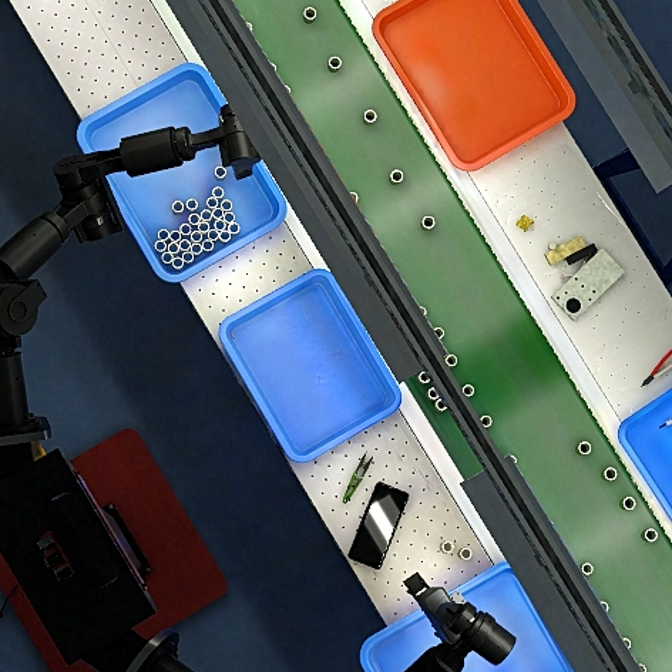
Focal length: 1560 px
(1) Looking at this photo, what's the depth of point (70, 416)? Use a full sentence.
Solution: Along the camera's viewing axis, point (70, 416) is 3.8 m out.
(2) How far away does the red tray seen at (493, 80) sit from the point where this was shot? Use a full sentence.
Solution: The camera sees the red tray seen at (493, 80) at a depth of 3.3 m.
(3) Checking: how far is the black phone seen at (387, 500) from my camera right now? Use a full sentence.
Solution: The distance from the camera to the black phone seen at (387, 500) is 3.1 m.
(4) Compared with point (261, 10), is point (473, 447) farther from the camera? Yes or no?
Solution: no
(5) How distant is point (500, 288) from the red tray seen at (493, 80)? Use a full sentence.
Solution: Between the red tray seen at (493, 80) and point (500, 288), the distance is 0.4 m.
